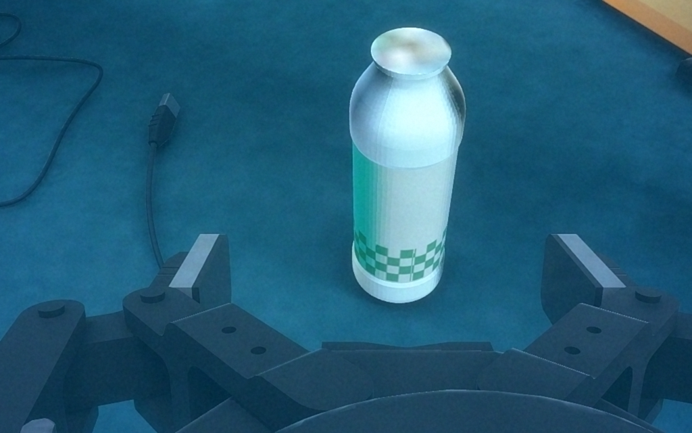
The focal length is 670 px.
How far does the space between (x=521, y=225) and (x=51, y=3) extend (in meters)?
0.333

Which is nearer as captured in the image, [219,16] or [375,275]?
[375,275]

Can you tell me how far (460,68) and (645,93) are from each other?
0.335 ft

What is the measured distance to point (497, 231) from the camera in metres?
0.306

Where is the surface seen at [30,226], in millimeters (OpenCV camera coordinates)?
(-145, 5, 310)

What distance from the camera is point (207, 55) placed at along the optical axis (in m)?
0.398

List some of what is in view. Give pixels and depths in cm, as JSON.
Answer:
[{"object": "usb cable", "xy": [164, 122], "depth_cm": 34.3}]

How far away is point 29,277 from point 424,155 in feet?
0.607

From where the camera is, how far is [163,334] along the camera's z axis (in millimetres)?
121

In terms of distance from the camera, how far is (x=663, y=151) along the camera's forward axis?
340mm

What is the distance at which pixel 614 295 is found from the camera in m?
0.138

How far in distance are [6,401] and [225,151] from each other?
0.248 m

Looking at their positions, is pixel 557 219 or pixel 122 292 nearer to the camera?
pixel 122 292

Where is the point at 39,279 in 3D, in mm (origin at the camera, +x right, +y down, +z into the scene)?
(-132, 27, 290)

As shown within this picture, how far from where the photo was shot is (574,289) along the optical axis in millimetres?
158

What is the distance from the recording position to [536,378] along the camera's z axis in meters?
0.095

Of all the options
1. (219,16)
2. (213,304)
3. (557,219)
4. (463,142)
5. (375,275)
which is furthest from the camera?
(219,16)

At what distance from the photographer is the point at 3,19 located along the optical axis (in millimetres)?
425
